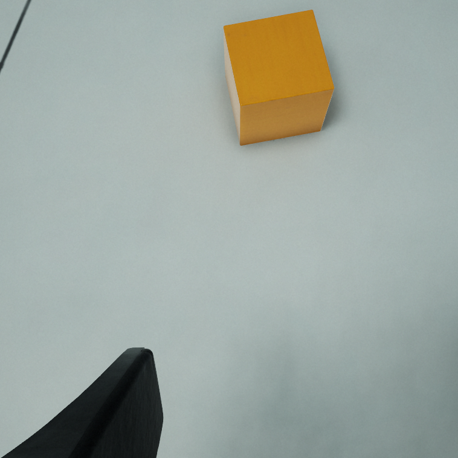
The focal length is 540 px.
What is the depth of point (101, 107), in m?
0.268
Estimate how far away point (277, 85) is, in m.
0.222
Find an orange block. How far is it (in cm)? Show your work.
Pixel: (275, 87)
Opposite edges: (268, 17), (290, 136)
Size in the image = sqrt((290 - 268)^2 + (136 - 17)^2) = 121 px
True size: about 5.4 cm
Distance = focal length * true size / size in the image = 540 * 5.4 / 121 = 24.1 cm
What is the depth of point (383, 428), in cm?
22.0
